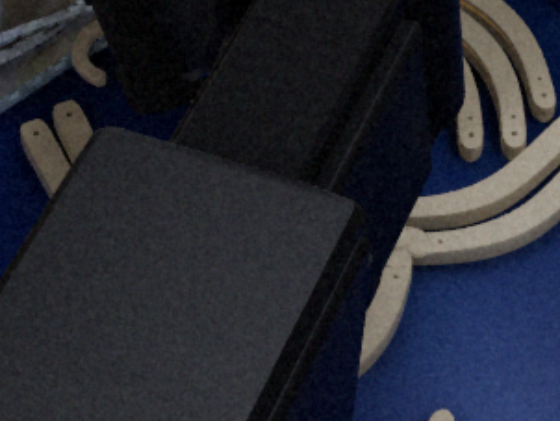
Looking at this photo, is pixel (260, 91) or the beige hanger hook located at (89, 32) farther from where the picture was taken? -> The beige hanger hook located at (89, 32).
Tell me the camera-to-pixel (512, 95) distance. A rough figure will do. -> 102 centimeters.
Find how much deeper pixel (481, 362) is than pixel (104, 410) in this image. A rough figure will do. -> 32 centimeters.
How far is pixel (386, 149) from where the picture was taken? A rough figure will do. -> 76 centimeters.
